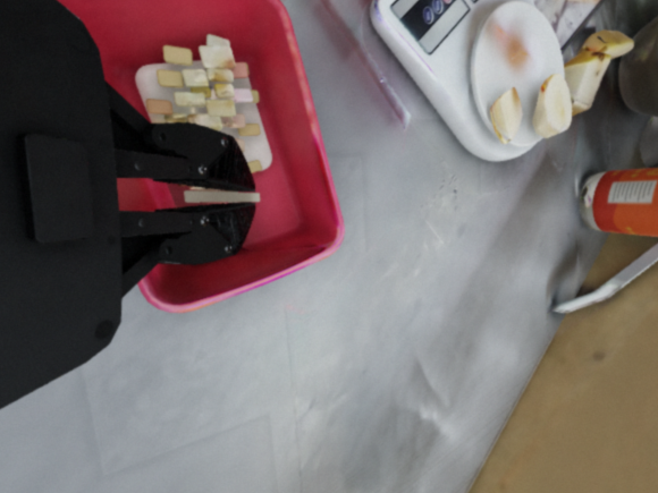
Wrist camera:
**The clear container @ <606, 201> is how far from the camera? A rough figure will do. Answer in a sentence.**
It's about 36cm away.

**The spot at pixel <494, 246> or the spot at pixel <124, 35>: which one is farther away from the camera? Answer in a sentence.**
I think the spot at pixel <494, 246>.

**Depth-wise, the spot at pixel <624, 47> or the white digital kitchen scale @ <495, 37>: which comes first? Answer in a sentence.**
The white digital kitchen scale @ <495, 37> is in front.

**Between the spot at pixel <170, 141> and the apple wedge @ <505, 119>, which is further from where the shot was taken? Answer in a sentence.**
The apple wedge @ <505, 119> sits farther back.

